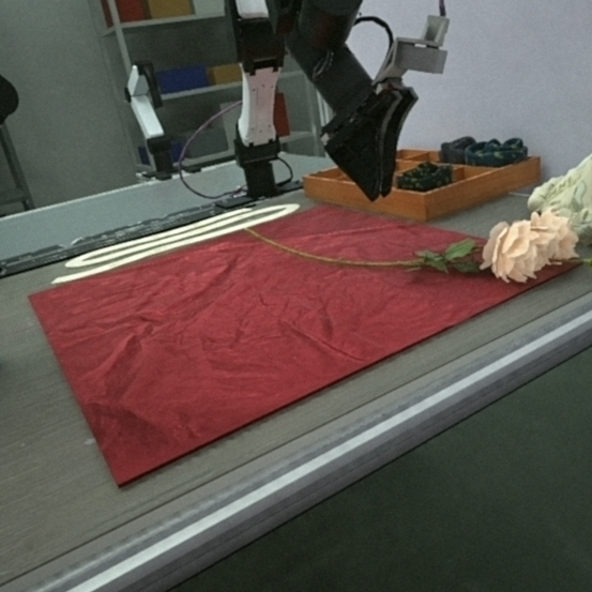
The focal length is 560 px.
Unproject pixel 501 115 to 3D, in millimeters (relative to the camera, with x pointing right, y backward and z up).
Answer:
(364, -993, 321)

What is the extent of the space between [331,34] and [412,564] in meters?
1.061

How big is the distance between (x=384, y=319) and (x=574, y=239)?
0.230 m

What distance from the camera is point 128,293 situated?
0.756 meters

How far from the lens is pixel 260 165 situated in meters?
1.151

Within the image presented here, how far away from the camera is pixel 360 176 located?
25.40 inches

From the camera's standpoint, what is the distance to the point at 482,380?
46.6 centimetres

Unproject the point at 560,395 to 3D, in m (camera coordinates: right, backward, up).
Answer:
(0.775, -1.637, -0.292)

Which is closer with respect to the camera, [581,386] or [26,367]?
[26,367]

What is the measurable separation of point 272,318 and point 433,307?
169 millimetres

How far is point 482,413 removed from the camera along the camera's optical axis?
1.621 meters

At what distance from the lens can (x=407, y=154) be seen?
1.204 meters

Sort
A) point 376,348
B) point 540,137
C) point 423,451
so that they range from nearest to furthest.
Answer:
point 376,348 < point 540,137 < point 423,451

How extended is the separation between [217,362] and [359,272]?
0.236m

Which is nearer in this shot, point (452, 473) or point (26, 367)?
point (26, 367)

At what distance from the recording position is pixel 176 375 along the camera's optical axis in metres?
0.528

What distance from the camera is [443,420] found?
0.455 m
